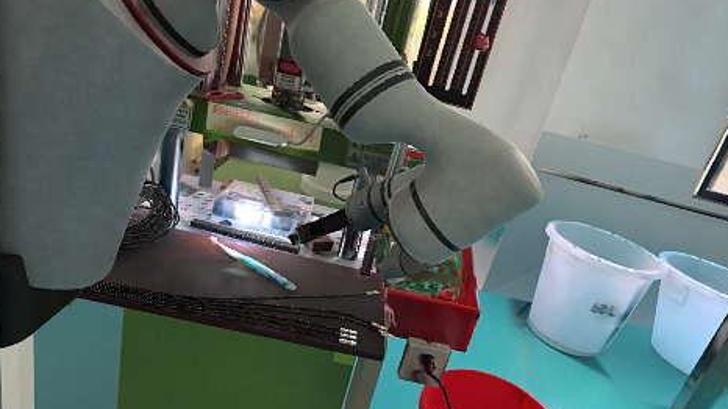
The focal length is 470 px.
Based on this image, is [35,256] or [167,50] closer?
[167,50]

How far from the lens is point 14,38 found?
319mm

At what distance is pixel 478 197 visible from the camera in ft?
1.060

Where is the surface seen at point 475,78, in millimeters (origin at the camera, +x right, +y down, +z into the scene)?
(195, -217, 831)

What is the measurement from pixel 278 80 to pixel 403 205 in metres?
0.604

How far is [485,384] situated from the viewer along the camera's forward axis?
1491mm

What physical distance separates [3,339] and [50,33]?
0.264 metres

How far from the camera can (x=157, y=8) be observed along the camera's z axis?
36.6 centimetres

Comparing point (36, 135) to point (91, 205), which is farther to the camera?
point (91, 205)

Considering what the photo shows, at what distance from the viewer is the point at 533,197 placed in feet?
1.056

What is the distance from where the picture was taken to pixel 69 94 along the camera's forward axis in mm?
343

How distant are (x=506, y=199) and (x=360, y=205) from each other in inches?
13.02

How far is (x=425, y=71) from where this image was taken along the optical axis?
2.711 feet

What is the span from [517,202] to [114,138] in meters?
0.311

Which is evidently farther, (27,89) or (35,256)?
(35,256)

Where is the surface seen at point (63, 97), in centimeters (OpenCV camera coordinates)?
(-21.5, -7.6, 34.3)

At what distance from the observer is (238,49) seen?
38.97 inches

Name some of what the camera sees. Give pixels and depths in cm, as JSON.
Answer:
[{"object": "white bucket", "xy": [602, 280], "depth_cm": 225.2}, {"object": "dark grey bar", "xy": [202, 224], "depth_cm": 90.4}]
